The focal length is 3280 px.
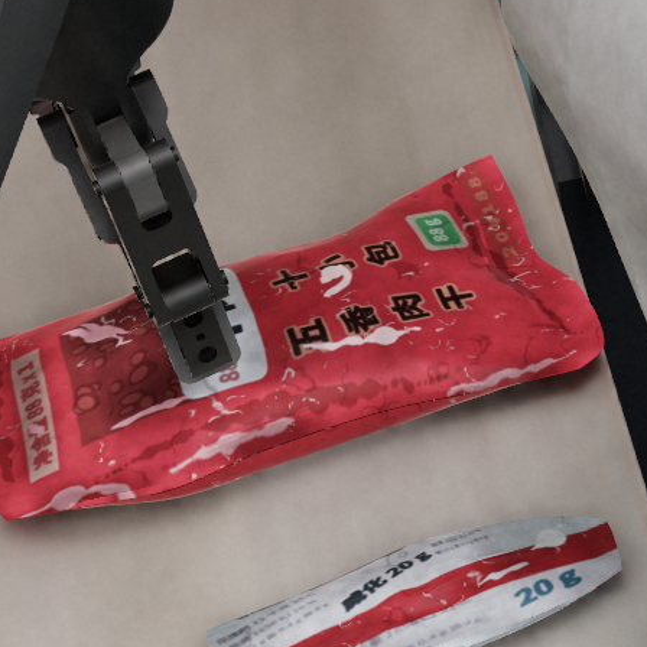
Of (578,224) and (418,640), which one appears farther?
(578,224)

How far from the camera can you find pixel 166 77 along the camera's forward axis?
142.7cm

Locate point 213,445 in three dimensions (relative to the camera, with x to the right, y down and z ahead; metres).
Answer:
(-0.041, 0.045, 1.217)

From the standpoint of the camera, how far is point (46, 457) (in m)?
1.236

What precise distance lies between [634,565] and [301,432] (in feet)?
0.461

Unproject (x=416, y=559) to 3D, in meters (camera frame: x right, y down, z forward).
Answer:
(0.033, 0.084, 1.161)

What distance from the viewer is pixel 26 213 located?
1377 mm

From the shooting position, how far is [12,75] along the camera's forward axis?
54.4cm

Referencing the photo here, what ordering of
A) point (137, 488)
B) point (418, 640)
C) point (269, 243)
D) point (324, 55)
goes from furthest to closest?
1. point (324, 55)
2. point (269, 243)
3. point (137, 488)
4. point (418, 640)

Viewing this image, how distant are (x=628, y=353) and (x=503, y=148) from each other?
0.111 meters

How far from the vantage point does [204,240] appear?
1000 millimetres

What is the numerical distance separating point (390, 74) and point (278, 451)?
23.5 cm

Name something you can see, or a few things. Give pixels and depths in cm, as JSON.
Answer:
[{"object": "red snack bag", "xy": [58, 416], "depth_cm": 124.6}]

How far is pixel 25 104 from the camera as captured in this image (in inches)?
21.61

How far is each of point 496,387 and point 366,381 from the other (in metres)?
0.051

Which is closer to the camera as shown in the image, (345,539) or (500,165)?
(345,539)

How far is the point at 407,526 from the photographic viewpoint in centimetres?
119.8

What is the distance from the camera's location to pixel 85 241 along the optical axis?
1.355m
